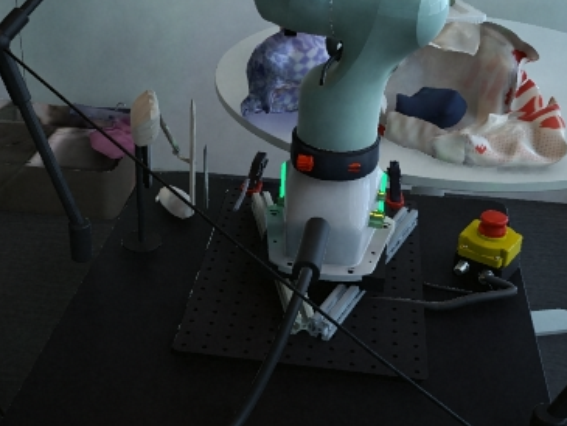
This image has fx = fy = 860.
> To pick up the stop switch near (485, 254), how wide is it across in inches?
3.6 inches
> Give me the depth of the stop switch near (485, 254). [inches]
46.8 inches
